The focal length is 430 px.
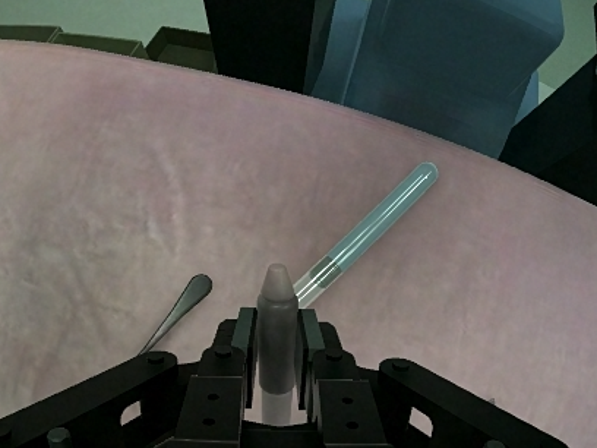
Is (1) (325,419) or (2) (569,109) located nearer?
(1) (325,419)

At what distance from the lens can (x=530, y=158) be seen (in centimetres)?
59.3

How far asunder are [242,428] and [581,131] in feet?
1.836

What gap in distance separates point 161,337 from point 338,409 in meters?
0.261

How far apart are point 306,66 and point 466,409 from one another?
0.530 meters

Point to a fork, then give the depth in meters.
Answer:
[201, 283], 0.327 meters

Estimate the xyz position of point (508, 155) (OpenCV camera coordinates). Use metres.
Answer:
(0.368, -0.124, 0.684)

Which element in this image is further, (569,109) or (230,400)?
(569,109)

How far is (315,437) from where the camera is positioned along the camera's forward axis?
8.0 centimetres

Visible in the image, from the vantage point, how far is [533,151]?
59.0cm

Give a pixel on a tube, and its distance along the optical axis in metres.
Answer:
[310,290], 0.315 metres

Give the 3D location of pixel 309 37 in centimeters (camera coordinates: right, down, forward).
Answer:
(1.8, -22.8, 49.0)

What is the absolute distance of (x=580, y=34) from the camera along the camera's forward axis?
4.360 ft

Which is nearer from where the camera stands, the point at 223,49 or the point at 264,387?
the point at 264,387

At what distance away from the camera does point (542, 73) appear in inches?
49.33

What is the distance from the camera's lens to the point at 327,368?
109 mm

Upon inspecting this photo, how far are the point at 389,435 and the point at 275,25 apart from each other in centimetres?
48.8

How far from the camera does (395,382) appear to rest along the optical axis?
10.3cm

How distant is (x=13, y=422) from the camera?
0.069 m
